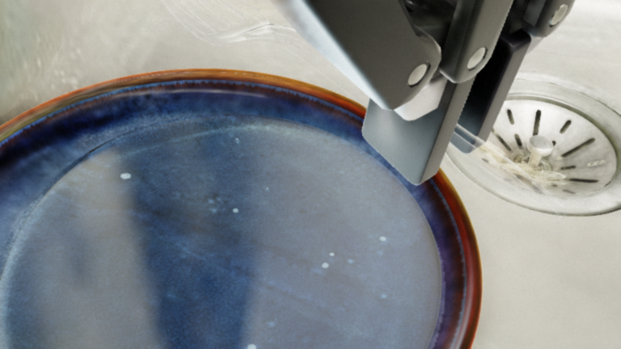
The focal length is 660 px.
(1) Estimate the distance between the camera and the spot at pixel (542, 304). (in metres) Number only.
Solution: 0.286
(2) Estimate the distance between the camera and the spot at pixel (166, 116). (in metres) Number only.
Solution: 0.330
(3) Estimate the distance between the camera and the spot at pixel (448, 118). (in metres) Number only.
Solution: 0.145
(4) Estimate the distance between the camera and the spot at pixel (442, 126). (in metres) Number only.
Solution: 0.147
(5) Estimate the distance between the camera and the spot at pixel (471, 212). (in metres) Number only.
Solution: 0.324
